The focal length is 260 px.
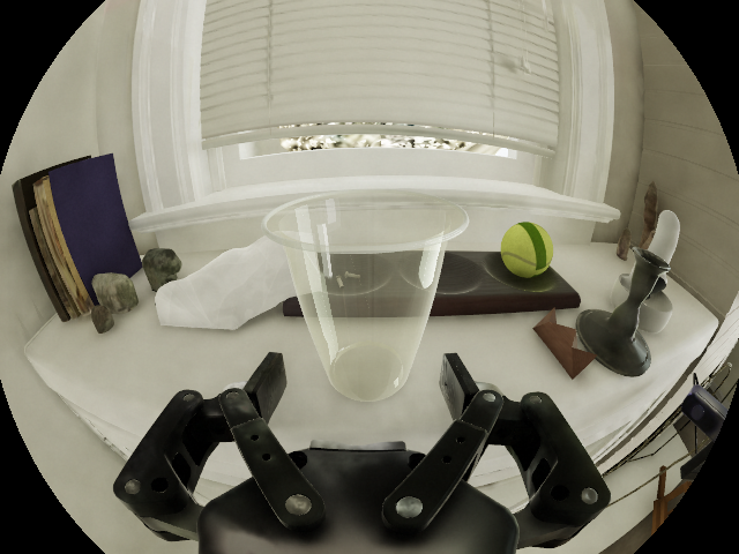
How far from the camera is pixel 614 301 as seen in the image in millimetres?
210

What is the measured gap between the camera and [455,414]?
0.338 feet

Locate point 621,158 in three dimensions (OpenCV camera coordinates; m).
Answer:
(0.489, -0.229, 0.306)

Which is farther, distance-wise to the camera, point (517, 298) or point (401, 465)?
point (517, 298)

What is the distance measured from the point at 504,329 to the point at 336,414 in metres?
0.154

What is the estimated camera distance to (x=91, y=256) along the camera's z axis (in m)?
0.215

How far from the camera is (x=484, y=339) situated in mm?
196

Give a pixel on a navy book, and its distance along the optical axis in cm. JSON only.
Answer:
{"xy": [80, 212], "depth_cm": 18.8}

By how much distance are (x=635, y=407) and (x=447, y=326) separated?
0.346 m

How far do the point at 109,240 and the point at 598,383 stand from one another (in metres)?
0.587

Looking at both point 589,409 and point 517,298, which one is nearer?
point 589,409

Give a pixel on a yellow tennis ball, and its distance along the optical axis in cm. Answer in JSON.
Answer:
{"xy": [532, 242], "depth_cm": 23.7}

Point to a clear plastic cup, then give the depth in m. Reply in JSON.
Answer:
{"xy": [388, 315], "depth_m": 0.106}

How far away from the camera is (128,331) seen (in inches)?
7.71

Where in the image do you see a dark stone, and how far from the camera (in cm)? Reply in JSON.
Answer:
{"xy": [152, 264], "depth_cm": 24.8}

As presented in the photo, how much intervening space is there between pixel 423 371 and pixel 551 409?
106 mm

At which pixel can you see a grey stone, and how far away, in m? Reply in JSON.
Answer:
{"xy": [117, 301], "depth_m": 0.211}

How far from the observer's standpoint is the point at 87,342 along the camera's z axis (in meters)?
0.171

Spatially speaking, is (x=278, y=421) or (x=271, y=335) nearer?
(x=278, y=421)

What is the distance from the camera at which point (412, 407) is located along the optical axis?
0.483 feet

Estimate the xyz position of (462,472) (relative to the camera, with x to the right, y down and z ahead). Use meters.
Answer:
(0.024, 0.050, 0.052)

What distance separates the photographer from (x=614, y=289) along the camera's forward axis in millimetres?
214

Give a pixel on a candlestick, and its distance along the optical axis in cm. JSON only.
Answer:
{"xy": [625, 357], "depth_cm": 14.3}
